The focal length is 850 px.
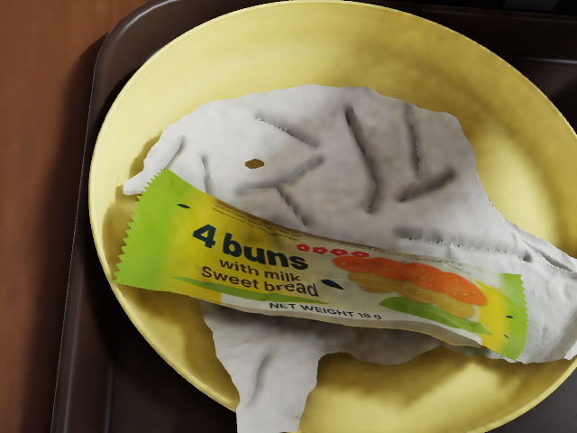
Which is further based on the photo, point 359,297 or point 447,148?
point 447,148

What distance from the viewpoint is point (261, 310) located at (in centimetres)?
25.4

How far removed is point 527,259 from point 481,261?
18mm

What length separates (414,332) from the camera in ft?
0.93

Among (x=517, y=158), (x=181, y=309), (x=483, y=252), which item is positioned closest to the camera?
(x=181, y=309)

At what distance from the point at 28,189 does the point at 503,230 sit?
174 mm

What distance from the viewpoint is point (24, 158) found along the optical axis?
31.8cm

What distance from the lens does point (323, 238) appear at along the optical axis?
285 mm

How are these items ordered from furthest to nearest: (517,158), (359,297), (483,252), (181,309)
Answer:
(517,158) > (483,252) > (181,309) > (359,297)

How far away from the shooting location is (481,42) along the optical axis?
1.223 ft

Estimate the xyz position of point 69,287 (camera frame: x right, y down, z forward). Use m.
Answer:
(-0.070, 0.023, 0.271)

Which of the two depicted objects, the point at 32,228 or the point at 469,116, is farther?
the point at 469,116

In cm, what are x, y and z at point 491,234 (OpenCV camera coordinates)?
(7.4, 0.7, 30.9)

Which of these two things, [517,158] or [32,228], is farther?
[517,158]

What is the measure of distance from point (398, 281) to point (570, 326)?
6.2cm

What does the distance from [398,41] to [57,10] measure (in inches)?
5.69

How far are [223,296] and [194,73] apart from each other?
11.3cm

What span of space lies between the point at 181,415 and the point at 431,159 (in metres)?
0.13

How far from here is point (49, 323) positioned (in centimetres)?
28.5

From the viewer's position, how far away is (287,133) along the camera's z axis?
0.32m

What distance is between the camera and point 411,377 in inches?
11.17

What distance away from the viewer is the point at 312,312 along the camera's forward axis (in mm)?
253

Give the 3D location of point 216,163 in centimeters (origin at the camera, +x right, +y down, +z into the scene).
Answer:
(-2.6, -1.9, 30.6)
